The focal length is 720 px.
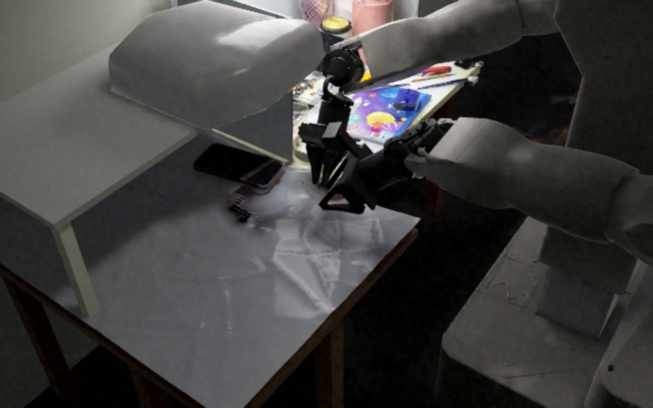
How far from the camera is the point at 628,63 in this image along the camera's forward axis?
987 millimetres

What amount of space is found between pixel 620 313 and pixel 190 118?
0.909 meters

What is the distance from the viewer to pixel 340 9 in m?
1.693

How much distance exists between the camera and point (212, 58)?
3.608 ft

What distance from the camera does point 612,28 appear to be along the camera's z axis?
971mm

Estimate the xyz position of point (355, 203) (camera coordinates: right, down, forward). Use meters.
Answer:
(0.046, -0.001, 1.143)

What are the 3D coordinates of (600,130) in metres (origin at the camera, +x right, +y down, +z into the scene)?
(0.408, -0.110, 1.067)

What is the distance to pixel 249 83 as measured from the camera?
110.3 centimetres

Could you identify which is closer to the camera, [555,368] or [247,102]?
[247,102]

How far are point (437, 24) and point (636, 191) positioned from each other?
558 millimetres

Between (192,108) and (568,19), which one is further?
(192,108)

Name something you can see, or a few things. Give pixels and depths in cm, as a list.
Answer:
- phone (245,172): 134.9 cm
- blue container (402,99): 152.2 cm
- dark cylindrical container (330,22): 165.8 cm

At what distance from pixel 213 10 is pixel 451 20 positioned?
1.345ft

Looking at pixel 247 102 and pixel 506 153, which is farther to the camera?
pixel 247 102

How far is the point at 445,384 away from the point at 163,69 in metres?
0.788

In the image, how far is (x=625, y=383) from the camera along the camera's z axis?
114.4cm

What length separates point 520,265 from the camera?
150.4cm

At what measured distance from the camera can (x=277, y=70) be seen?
3.719ft
